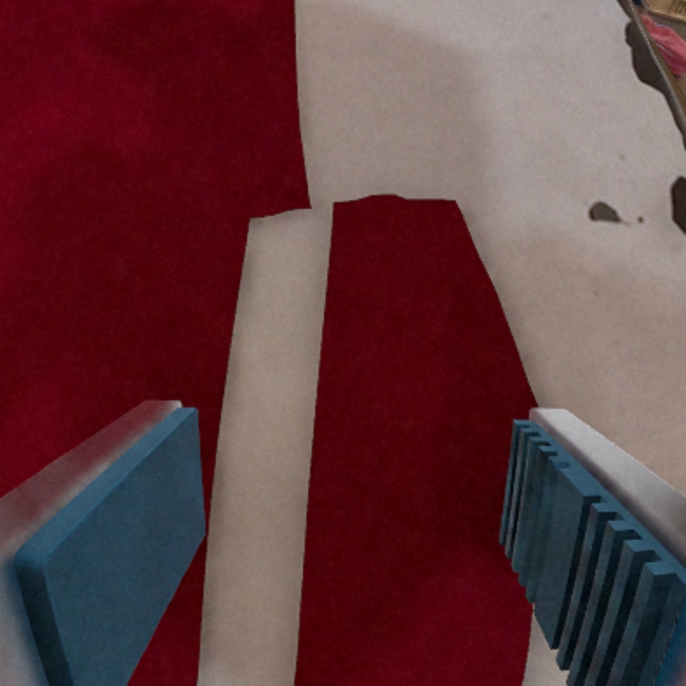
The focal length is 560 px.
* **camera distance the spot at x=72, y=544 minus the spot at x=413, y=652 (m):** -0.076
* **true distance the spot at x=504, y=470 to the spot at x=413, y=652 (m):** 0.049
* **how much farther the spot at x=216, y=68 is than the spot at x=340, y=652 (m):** 0.070
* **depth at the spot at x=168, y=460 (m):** 0.067
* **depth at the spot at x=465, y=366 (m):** 0.142
